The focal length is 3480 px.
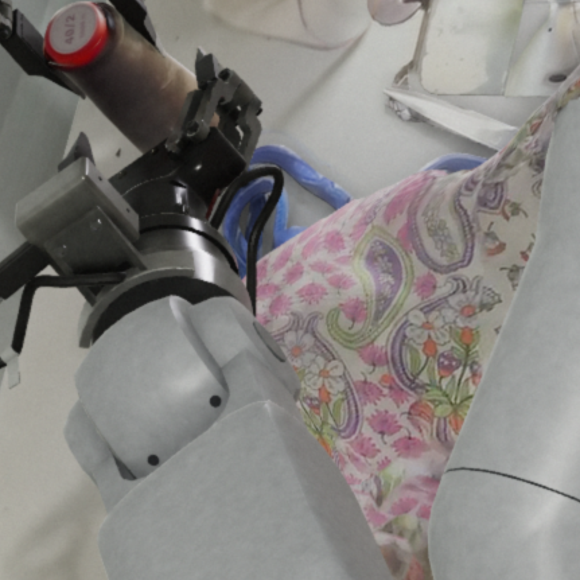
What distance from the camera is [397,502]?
1744 mm

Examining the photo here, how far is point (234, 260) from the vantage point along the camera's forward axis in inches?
63.76

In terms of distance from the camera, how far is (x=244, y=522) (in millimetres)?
1377

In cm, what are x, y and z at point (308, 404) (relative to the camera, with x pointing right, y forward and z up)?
(1.0, 177.6, -5.8)

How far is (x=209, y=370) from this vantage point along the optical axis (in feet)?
4.876

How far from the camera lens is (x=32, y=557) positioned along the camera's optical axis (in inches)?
75.30

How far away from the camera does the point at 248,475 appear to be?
1397 mm

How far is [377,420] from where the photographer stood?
69.05 inches

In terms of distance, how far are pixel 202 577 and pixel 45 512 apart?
1.835 feet

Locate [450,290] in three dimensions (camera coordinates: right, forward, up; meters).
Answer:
(0.080, 1.748, 0.000)

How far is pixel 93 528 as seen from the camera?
1895 mm

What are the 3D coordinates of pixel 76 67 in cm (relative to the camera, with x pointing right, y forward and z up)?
(-10.7, 173.9, 11.1)

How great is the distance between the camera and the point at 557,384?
4.071 ft
